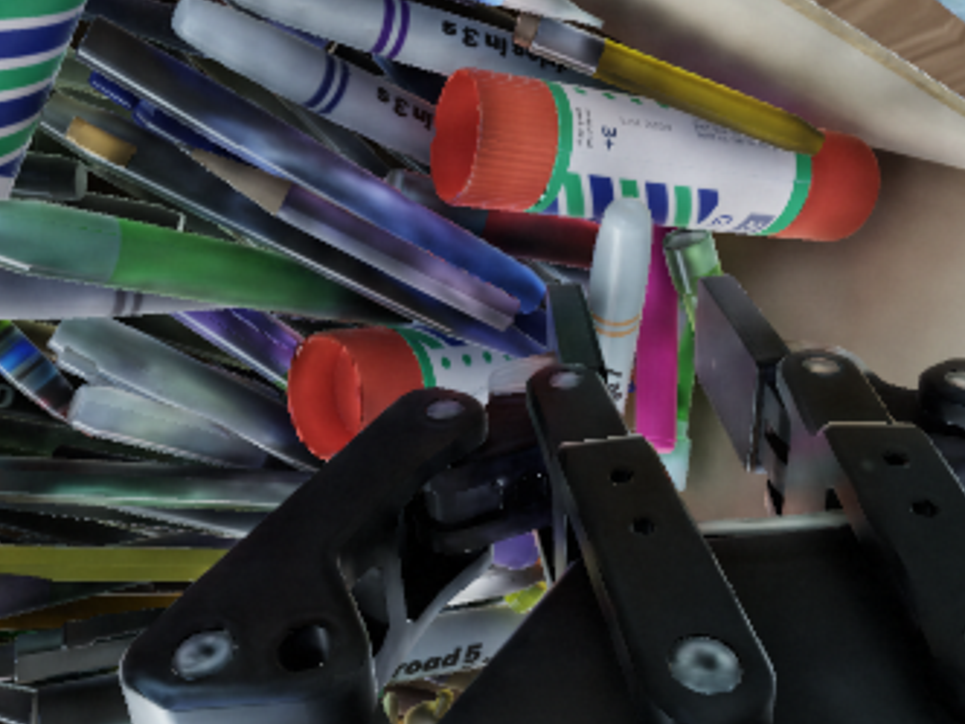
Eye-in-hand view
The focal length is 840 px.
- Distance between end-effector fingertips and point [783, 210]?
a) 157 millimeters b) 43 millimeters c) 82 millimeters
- b
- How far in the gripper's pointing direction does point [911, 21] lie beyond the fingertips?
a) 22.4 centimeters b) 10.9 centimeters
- b
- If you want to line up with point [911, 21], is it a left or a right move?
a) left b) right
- b
